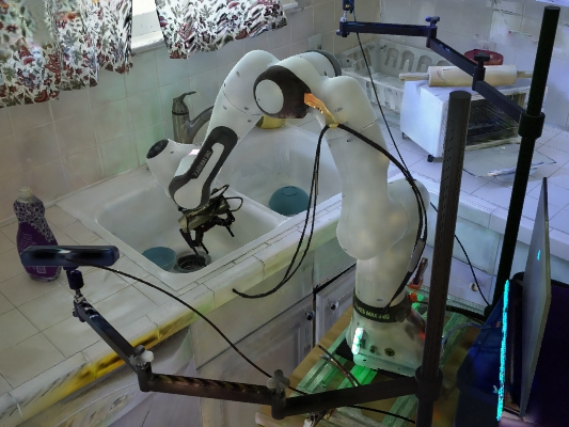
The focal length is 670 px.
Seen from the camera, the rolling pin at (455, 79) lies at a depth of 6.6 ft.
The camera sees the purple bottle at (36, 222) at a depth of 4.9 ft.
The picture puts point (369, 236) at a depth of 4.2 ft.
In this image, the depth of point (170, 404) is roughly 5.2 ft.
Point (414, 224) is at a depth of 4.5 ft.
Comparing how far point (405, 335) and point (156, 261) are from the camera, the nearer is point (405, 335).
